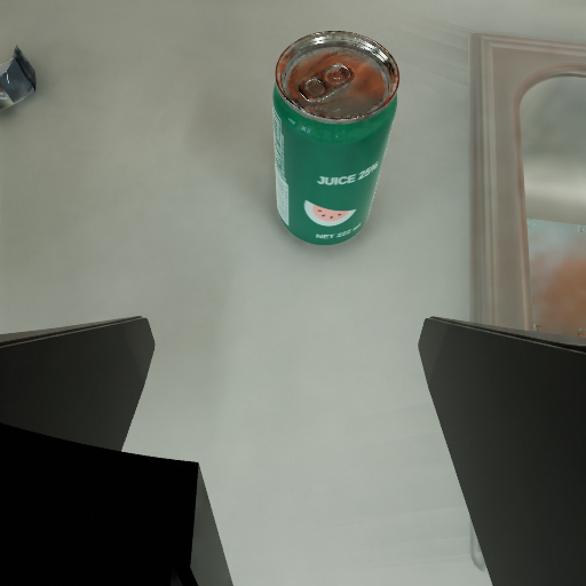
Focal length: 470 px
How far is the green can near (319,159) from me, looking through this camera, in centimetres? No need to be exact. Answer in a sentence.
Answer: The distance between the lens and the green can near (319,159) is 21 centimetres.
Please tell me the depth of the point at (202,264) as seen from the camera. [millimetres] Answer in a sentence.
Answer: In this image, the depth of the point at (202,264) is roughly 283 millimetres.
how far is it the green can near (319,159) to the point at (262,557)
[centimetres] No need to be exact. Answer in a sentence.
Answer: The point at (262,557) lies at a distance from the green can near (319,159) of about 18 centimetres.
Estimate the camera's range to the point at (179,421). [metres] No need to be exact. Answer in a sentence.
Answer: Relative to the camera, the point at (179,421) sits at a depth of 0.24 metres.
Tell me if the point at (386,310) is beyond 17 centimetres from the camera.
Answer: Yes
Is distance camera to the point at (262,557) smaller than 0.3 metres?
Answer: Yes
